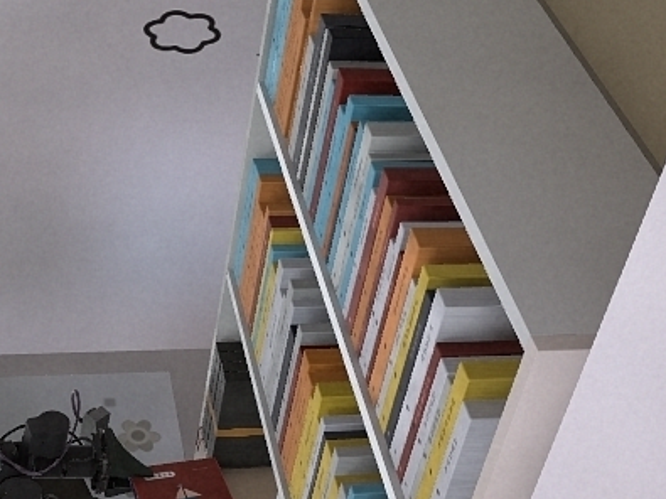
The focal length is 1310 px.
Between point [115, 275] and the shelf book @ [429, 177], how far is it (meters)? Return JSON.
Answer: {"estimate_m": 2.36}
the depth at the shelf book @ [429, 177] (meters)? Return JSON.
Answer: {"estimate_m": 1.46}
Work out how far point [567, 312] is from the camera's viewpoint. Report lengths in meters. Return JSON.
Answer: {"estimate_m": 1.11}
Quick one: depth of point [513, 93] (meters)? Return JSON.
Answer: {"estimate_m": 1.37}
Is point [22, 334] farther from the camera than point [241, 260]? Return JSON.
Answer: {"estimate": true}
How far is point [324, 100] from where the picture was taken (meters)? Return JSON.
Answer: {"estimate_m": 1.69}
